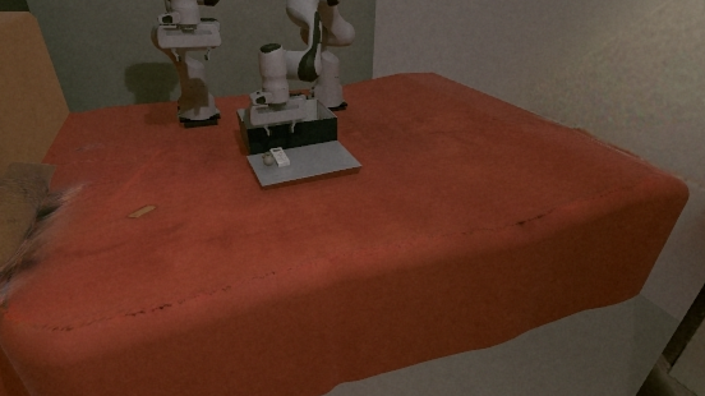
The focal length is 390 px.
[request] Give me the depth of point (257, 146). In feet, please. Reply in plain English.
[reply] Around 4.8 feet.
[request] Give me the depth of point (184, 36). In feet, please. Reply in plain English.
[reply] Around 4.4 feet.
[request] Give me the depth of the white box lid at (302, 169). In feet, please. Reply in plain English.
[reply] Around 4.5 feet.
[request] Give me the depth of point (281, 60). In feet, please. Reply in plain English.
[reply] Around 4.2 feet.
[request] Give me the depth of point (234, 41). In feet, please. Reply in plain English.
[reply] Around 9.5 feet.
[request] Give me the depth of point (288, 76). In feet, please. Reply in plain English.
[reply] Around 4.4 feet.
[request] Tell me the distance from the viewpoint to point (190, 73). In feet, please. Reply in plain English.
[reply] Around 5.5 feet.
[request] What depth would a depth sensor at the camera report for point (308, 97) (feet)? Reply in plain English.
[reply] I'd say 6.8 feet.
